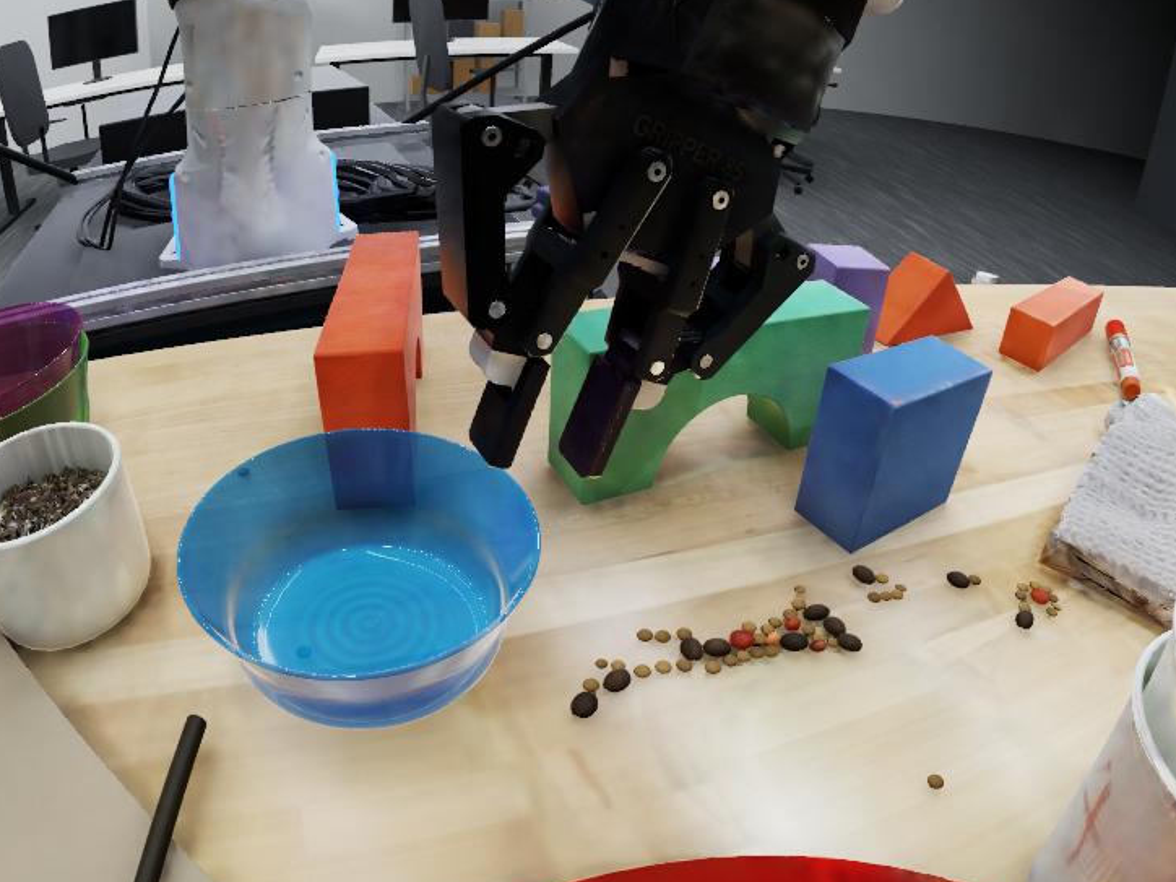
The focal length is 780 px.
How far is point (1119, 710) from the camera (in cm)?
26.0
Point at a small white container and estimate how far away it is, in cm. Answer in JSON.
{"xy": [34, 590], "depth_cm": 20.5}
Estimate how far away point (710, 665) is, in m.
0.266
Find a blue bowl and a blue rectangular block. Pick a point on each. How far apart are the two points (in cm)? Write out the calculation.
Blue bowl: at (320, 616), depth ≈ 25.5 cm
Blue rectangular block: at (912, 455), depth ≈ 31.4 cm
Difference in the image plane ≈ 23.3 cm
Depth difference = 31.4 - 25.5 = 5.9 cm
Straight-line distance = √(difference in the image plane² + depth difference²) = √(23.3² + 5.9²) = 24.0 cm
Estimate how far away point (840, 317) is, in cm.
35.7
